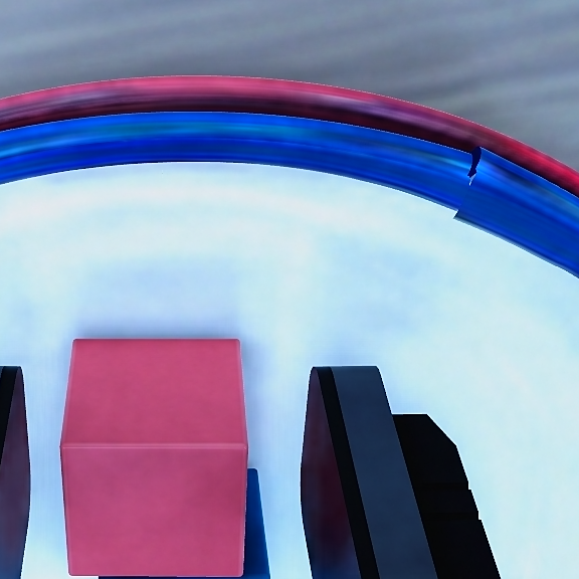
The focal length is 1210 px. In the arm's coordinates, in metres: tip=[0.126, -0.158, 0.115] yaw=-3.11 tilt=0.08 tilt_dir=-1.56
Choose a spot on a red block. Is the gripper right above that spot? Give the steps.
Red block: at (171, 405)
Spot straight below the gripper: (164, 363)
Error right in the picture: about 0.000 m
Error up in the picture: about 0.004 m
Picture right, in the arm's axes = (cos(yaw), sin(yaw)) = (cos(-3.11), sin(-3.11)) = (-1.000, -0.032)
Picture up, in the arm's axes = (-sin(yaw), cos(yaw)) = (0.032, -1.000)
Move = error right * picture right + error up * picture up = 0.000 * (-1.000, -0.032) + 0.004 * (0.032, -1.000) = (0.000, -0.004) m
Goal = tip + move = (0.126, -0.158) + (0.000, -0.004) = (0.126, -0.162) m
Distance to move = sqrt(0.000^2 + (-0.004)^2) = 0.004 m
Lined up (within 0.02 m)? 0.004 < 0.02, so yes
